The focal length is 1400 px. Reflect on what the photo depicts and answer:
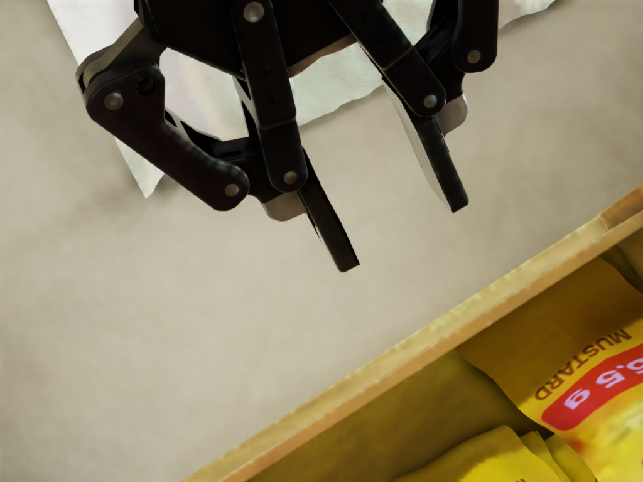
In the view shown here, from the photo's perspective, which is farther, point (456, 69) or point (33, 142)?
point (33, 142)

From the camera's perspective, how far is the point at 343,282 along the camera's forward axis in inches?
22.76

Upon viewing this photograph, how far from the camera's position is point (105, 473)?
57.2 centimetres

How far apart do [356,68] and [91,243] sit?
0.132 metres

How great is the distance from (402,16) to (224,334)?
0.152 metres

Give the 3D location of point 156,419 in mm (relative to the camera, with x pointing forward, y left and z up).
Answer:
(574, 67, -73)

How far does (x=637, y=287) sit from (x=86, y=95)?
177 millimetres

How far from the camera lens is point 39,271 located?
58.2 centimetres

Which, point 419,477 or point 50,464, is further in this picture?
point 50,464

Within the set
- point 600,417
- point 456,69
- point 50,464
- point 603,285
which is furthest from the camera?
point 50,464

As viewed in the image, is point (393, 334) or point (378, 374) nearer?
point (378, 374)

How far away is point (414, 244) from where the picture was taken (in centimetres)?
57.9

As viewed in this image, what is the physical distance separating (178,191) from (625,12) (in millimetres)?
202

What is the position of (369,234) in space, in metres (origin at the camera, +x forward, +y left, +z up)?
(0.580, -0.020, 0.003)

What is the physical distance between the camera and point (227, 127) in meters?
0.583

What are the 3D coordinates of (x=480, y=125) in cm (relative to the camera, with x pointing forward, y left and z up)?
(58.4, -6.6, 4.8)

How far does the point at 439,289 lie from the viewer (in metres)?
0.577

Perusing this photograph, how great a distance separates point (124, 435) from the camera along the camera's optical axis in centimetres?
57.4

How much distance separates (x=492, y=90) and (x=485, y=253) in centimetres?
6.8

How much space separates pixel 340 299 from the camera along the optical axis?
1.894 ft

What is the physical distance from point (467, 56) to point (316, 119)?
0.161 meters

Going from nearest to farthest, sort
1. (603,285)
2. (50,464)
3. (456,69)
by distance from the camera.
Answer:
(603,285) → (456,69) → (50,464)

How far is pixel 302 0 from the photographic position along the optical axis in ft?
1.344
